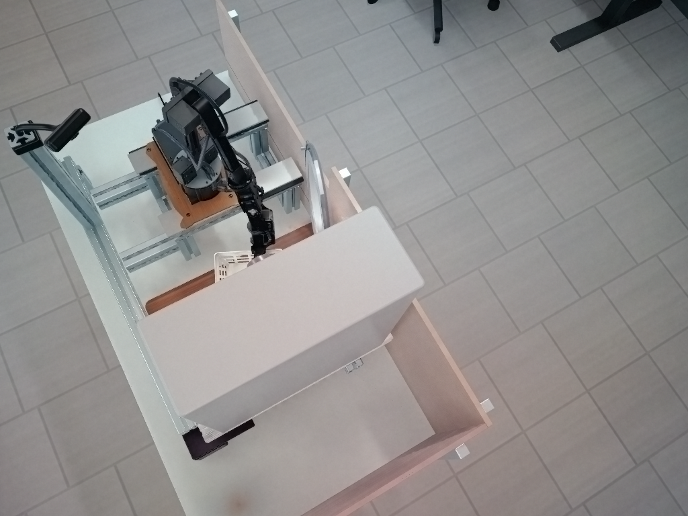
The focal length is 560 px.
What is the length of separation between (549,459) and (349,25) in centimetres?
204.8

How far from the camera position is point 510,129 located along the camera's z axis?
2.525 meters

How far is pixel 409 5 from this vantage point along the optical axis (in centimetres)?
272.3

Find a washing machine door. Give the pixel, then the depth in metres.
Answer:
(314, 173), 1.040 metres

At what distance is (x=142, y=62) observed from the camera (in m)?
2.494

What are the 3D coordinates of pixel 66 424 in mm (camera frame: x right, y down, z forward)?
(-965, 580, 1963)

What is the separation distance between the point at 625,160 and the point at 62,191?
2305 millimetres

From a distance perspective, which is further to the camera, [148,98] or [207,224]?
[148,98]

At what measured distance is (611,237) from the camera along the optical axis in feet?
7.804

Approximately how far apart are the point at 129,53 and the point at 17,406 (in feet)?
5.025

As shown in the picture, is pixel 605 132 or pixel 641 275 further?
pixel 605 132

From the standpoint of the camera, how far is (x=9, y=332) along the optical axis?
205.5 centimetres

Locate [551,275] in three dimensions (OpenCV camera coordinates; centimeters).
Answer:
(84.3, 7.2, 229.8)

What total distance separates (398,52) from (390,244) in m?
2.035

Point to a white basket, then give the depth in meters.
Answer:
(232, 271), 1.273 meters

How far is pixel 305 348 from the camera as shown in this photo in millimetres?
763

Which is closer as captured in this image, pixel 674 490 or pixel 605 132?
pixel 674 490

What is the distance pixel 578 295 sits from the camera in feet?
7.470

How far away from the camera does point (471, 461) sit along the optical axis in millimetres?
2026
